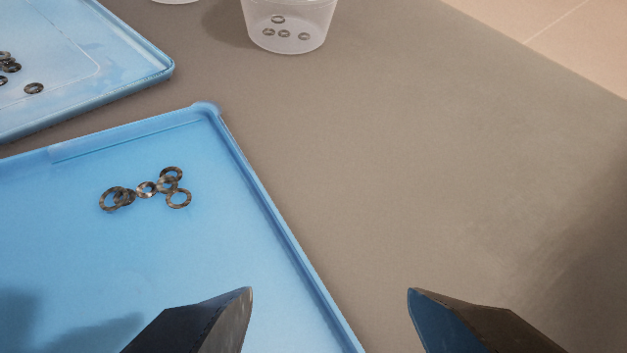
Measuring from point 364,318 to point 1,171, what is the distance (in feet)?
0.863

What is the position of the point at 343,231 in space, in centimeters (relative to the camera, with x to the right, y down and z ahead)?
(2.1, 3.9, 25.2)

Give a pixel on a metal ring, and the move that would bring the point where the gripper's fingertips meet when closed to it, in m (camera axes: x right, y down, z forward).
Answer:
(125,196), offset (-0.131, -0.023, 0.133)

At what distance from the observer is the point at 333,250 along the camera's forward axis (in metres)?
0.242

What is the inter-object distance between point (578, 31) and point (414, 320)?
1.053 m

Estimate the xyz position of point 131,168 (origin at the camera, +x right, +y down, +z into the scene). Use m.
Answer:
(-0.134, -0.006, 0.268)

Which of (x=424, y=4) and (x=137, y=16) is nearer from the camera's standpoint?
(x=137, y=16)

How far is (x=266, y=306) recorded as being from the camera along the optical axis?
0.695 ft

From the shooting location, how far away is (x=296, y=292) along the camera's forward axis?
21.9 cm

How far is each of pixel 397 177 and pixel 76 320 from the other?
0.230m

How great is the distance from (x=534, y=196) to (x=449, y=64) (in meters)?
0.185

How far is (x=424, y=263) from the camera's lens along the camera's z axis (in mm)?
242

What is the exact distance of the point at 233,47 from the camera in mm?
388

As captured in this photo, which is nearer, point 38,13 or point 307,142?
point 307,142

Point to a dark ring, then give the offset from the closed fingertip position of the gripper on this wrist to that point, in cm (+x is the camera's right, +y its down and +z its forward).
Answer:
[167,200], offset (-10.6, -2.0, 13.9)

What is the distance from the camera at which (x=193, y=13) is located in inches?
16.79

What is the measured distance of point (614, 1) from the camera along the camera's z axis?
1.014 m

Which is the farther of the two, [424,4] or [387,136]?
[424,4]

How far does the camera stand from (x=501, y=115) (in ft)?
1.163
